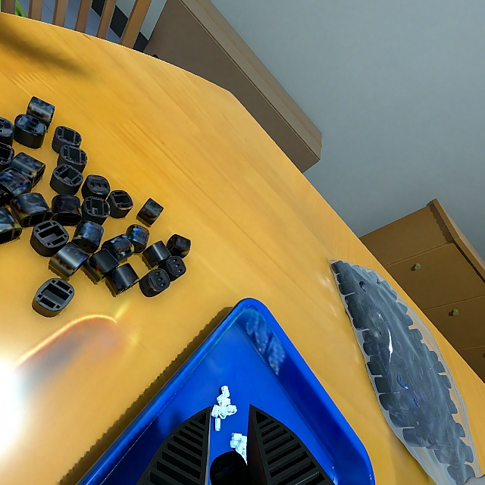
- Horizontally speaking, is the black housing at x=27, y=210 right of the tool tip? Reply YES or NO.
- NO
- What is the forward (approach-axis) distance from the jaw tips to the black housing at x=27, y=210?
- Roughly 5.1 cm.
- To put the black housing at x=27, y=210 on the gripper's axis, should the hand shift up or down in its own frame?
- Up.
